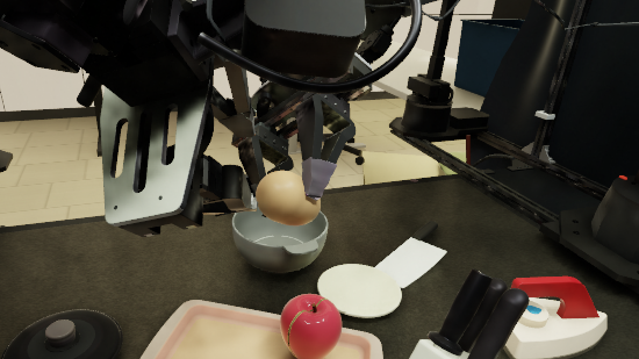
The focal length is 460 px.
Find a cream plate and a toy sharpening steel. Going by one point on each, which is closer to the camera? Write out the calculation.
Cream plate: pixel (354, 280), depth: about 57.8 cm
Toy sharpening steel: pixel (479, 280), depth: about 29.9 cm
Comparison: 29.9 < 57.8
Closer to the camera: toy sharpening steel
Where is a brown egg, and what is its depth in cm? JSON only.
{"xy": [284, 202], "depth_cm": 34.9}
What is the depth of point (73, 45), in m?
0.163
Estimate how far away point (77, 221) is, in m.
0.703
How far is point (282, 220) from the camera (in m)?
0.360
